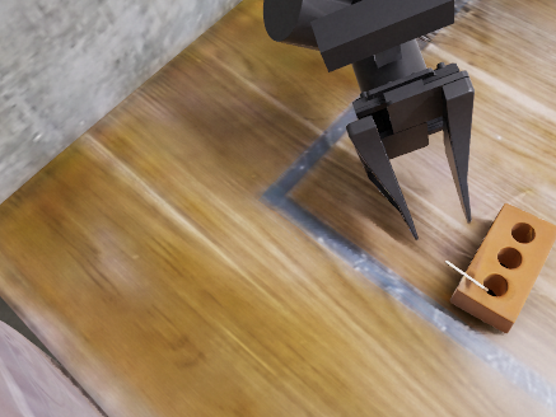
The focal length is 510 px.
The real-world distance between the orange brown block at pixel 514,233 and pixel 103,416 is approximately 0.411 m.
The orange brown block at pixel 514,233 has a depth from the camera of 0.456 m.
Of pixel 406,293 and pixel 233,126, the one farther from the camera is pixel 233,126.
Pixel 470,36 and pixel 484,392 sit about 0.407 m from each other.
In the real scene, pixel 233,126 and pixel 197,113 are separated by 0.047 m, point to point.
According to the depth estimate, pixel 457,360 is 0.427 m from the camera.
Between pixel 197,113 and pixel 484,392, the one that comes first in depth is pixel 484,392.
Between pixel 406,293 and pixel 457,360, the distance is 0.075 m.
